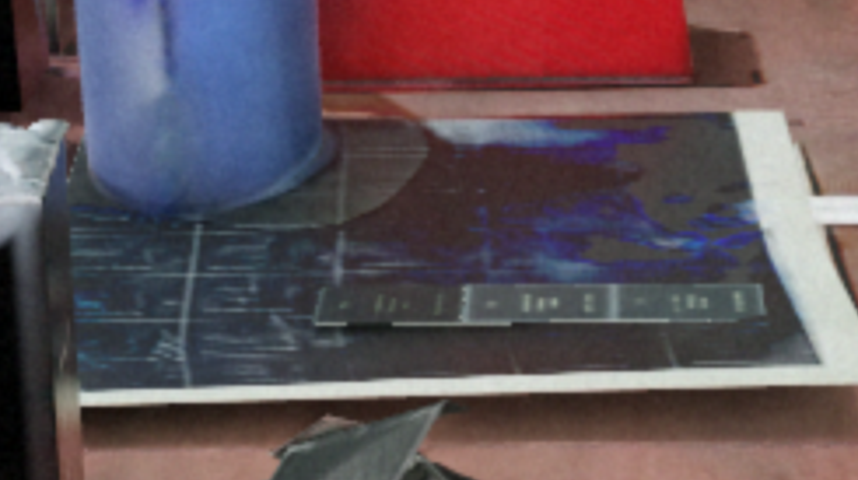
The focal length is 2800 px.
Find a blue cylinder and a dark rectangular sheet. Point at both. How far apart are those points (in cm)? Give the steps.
Blue cylinder: pixel (201, 33), depth ≈ 84.7 cm
Dark rectangular sheet: pixel (555, 187), depth ≈ 87.9 cm
Gap in the image plane ≈ 12.0 cm
Depth gap = 87.9 - 84.7 = 3.2 cm
Total distance = sqrt(gap in the image plane^2 + depth gap^2) = sqrt(12.0^2 + 3.2^2) = 12.4 cm
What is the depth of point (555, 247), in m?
0.840
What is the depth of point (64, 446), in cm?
67.7
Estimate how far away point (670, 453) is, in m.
0.730
